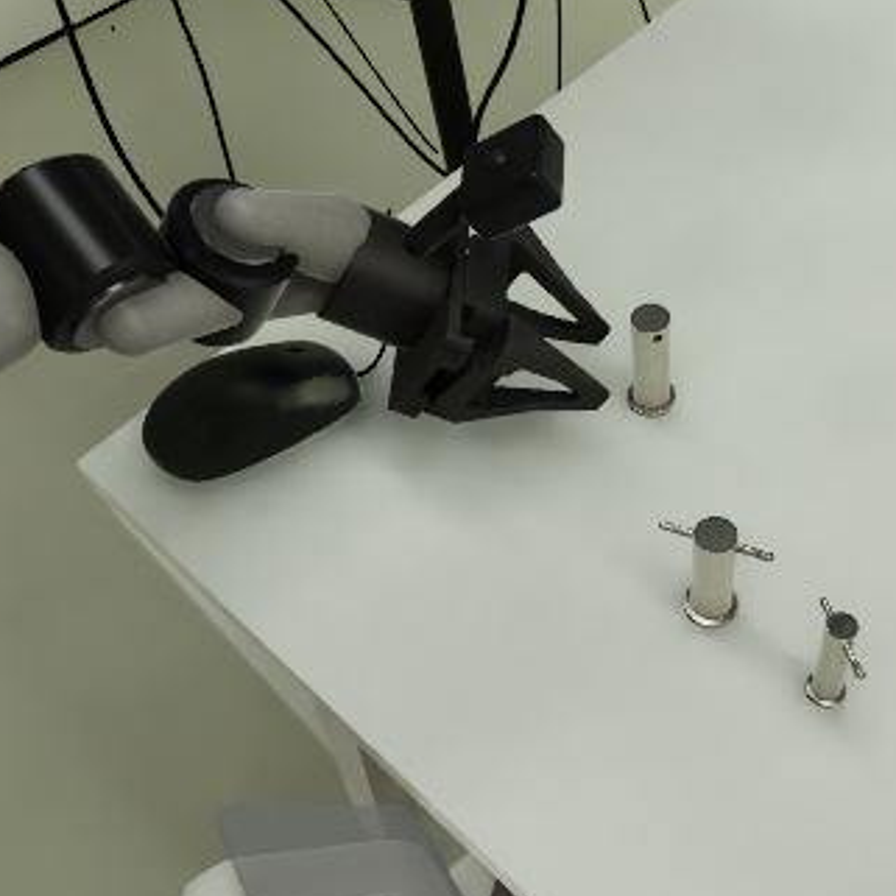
Prompt: Let me know the length of the black computer mouse at (235, 400).
[A] 22.1 cm
[B] 5.8 cm
[C] 43.1 cm
[D] 11.3 cm
Response: D

Prompt: Estimate, in the real 3D scene, the distance from the wide silver metal pin at (654, 344) to the black computer mouse at (235, 400).
[A] 21.4 cm
[B] 8.1 cm
[C] 13.2 cm
Response: A

Prompt: Quick check: width of the black computer mouse at (235, 400)?
[A] 4.2 cm
[B] 2.0 cm
[C] 2.9 cm
[D] 6.1 cm
Response: D

